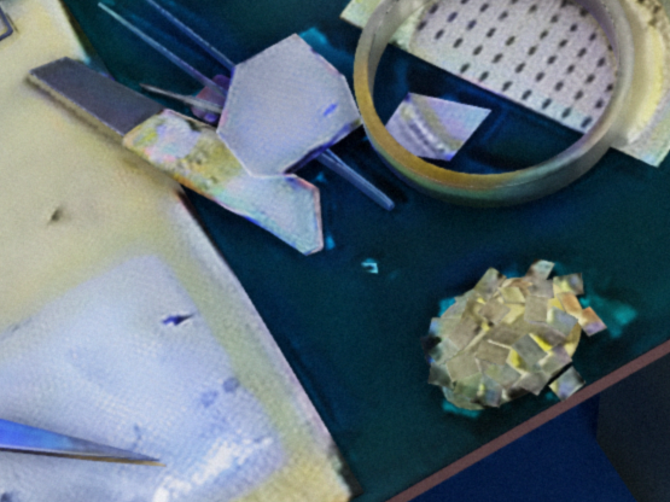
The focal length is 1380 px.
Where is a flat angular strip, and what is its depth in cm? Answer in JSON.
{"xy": [278, 214], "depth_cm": 44.7}
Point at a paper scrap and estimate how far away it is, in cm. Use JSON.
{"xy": [433, 127], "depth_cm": 45.0}
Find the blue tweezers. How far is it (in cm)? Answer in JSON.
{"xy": [6, 439], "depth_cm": 43.6}
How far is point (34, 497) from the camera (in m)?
0.44
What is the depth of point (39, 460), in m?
0.44
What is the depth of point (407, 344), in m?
0.43
